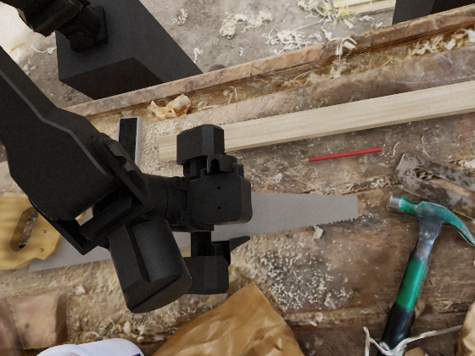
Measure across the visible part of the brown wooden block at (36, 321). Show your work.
Real size ≈ 7.2 cm
Edges: (15, 325), (68, 316)
Size in pixels = sqrt((68 - 15)^2 + (325 - 316)^2) = 54 px
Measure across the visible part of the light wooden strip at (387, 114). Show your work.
Real size ≈ 3.7 cm
Edges: (384, 96), (389, 125)
Size in pixels = sqrt((389 - 384)^2 + (125 - 96)^2) = 29 px
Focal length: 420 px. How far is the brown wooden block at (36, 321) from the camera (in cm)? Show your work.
Depth = focal length * real size / size in pixels = 420 * 7.2 / 54 = 56.0 cm
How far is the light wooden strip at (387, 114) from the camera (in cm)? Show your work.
Depth = focal length * real size / size in pixels = 420 * 3.7 / 29 = 53.6 cm
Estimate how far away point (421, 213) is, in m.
0.494
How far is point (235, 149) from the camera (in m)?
0.587
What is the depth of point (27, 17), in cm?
54.9
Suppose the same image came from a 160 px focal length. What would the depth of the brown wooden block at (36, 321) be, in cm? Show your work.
Depth = focal length * real size / size in pixels = 160 * 7.2 / 54 = 21.3 cm
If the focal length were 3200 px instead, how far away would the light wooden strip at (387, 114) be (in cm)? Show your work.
Depth = focal length * real size / size in pixels = 3200 * 3.7 / 29 = 408.3 cm
